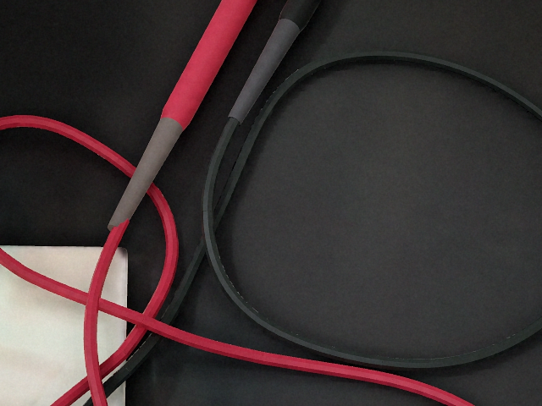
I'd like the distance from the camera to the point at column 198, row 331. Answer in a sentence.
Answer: The point at column 198, row 331 has a depth from the camera of 47.7 cm.
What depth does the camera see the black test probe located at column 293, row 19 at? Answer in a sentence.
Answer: From the lens, the black test probe located at column 293, row 19 is about 51.8 cm away.
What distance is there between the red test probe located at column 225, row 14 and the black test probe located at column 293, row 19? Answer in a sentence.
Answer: Measured point to point, the red test probe located at column 225, row 14 and the black test probe located at column 293, row 19 are 2.0 cm apart.
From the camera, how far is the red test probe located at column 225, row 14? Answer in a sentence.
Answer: The z-distance from the camera to the red test probe located at column 225, row 14 is 51.4 cm.
